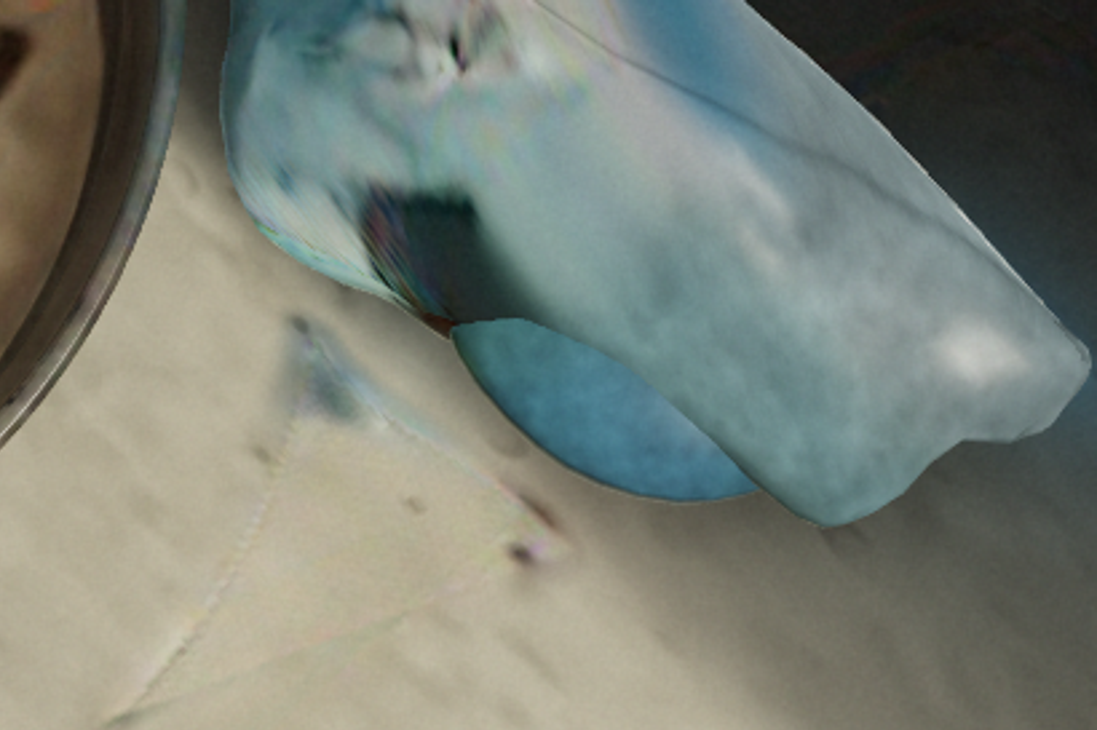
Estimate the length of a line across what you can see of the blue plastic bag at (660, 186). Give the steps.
Physical size ≈ 8.2 cm
Edges: (489, 404), (782, 34)
Size in the image = √((782 − 489)² + (404 − 34)²) = 472 px
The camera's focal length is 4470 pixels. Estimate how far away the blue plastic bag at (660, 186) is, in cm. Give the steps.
Depth = focal length × physical size ÷ size in the image = 4470 × 8.2 ÷ 472 = 77.7 cm
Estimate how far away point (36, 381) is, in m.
0.787
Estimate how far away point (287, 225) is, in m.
0.798
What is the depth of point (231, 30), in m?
0.806
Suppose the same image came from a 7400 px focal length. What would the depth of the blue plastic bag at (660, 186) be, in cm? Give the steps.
Depth = focal length × physical size ÷ size in the image = 7400 × 8.2 ÷ 472 = 128.6 cm
